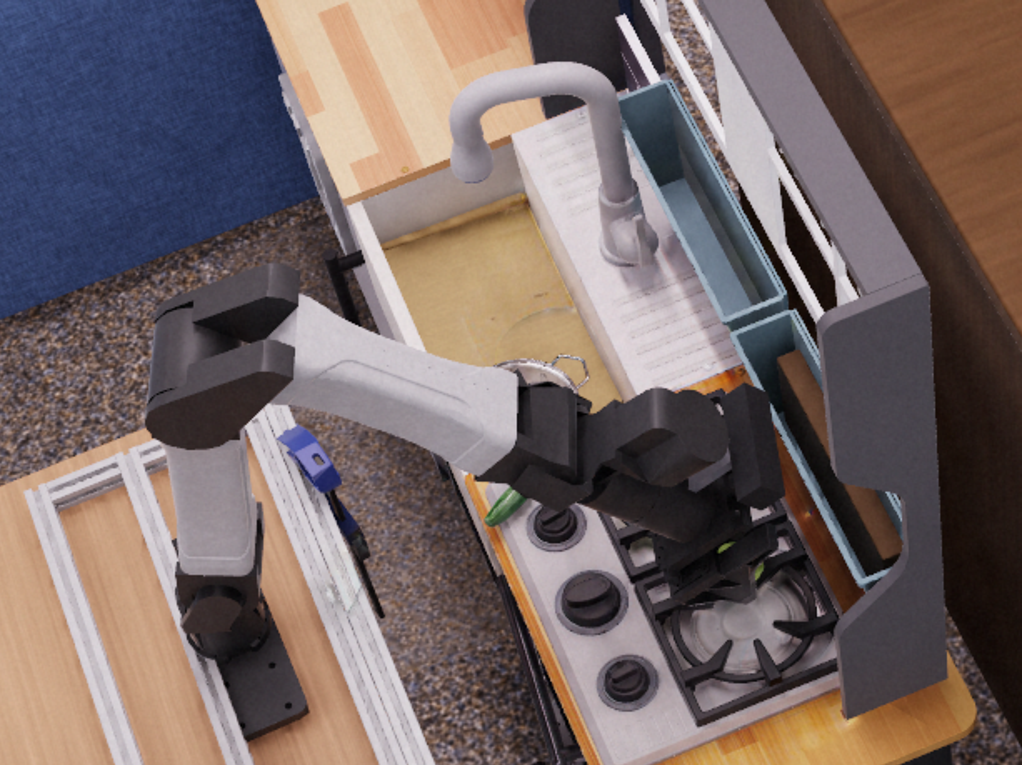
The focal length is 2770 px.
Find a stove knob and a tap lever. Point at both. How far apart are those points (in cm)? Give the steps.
Stove knob: pixel (591, 610), depth ≈ 218.9 cm
Tap lever: pixel (629, 244), depth ≈ 233.2 cm
Offset across the image ≈ 30.4 cm
Depth offset = 233.2 - 218.9 = 14.3 cm
Distance = √(offset across the image² + depth offset²) = √(30.4² + 14.3²) = 33.6 cm
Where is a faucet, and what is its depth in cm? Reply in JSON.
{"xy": [475, 167], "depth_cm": 226.9}
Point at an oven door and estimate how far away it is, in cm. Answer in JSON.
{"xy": [521, 630], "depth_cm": 228.0}
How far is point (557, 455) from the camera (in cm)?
196.9
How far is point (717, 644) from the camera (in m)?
2.16
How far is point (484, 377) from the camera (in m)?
1.96
